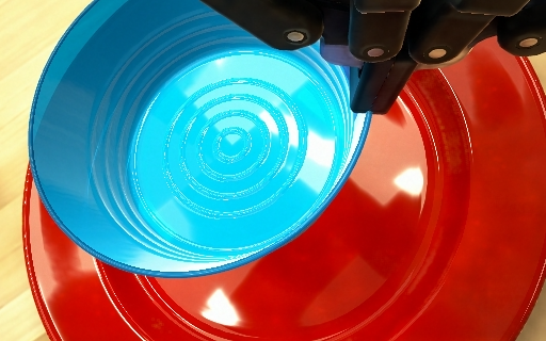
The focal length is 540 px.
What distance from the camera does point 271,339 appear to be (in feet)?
0.829

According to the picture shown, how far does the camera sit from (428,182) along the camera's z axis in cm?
25.5

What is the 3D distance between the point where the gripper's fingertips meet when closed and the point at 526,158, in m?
0.101

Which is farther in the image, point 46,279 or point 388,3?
point 46,279

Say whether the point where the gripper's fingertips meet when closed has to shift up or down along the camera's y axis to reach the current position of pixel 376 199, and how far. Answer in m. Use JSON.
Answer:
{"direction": "down", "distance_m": 0.040}

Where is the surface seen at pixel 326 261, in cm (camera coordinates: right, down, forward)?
(2.6, 4.3, 25.5)

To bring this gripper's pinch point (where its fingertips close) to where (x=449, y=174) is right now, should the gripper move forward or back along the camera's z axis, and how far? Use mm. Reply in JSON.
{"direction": "forward", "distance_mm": 81}

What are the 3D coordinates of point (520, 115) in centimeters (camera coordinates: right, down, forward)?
(10.7, -2.4, 23.4)

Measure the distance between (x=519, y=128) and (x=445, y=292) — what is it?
78mm

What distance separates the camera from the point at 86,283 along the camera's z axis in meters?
0.268

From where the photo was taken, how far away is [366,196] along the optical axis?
25.9 centimetres

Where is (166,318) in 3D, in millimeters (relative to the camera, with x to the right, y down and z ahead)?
(-52, 73, 266)

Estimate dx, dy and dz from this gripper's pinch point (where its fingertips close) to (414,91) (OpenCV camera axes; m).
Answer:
(0.041, -0.013, 0.098)

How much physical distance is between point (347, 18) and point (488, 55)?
0.495 feet

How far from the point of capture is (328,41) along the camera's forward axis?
129 millimetres

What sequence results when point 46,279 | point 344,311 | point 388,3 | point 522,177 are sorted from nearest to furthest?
point 388,3
point 522,177
point 344,311
point 46,279

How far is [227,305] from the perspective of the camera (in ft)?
0.860

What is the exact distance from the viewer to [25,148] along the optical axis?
322mm

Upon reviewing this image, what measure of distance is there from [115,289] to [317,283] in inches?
3.94

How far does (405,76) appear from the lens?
0.138m

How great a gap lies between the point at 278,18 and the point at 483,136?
0.161m

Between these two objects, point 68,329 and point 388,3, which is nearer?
point 388,3

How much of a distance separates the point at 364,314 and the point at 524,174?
0.093 meters

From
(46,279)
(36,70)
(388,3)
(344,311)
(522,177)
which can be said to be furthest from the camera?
(36,70)

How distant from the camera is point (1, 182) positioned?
1.049 feet

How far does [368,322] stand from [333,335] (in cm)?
1.7

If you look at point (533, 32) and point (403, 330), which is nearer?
point (533, 32)
